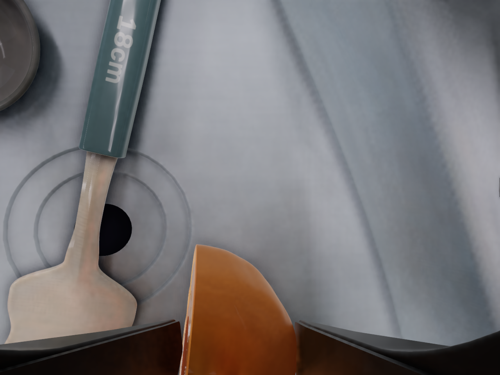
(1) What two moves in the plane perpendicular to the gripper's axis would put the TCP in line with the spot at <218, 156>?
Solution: 0.7 cm left, 3.9 cm up.
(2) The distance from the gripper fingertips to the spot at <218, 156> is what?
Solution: 5.8 cm.
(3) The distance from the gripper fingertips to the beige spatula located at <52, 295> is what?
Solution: 6.3 cm.
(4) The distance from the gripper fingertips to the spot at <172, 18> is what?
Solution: 10.1 cm.
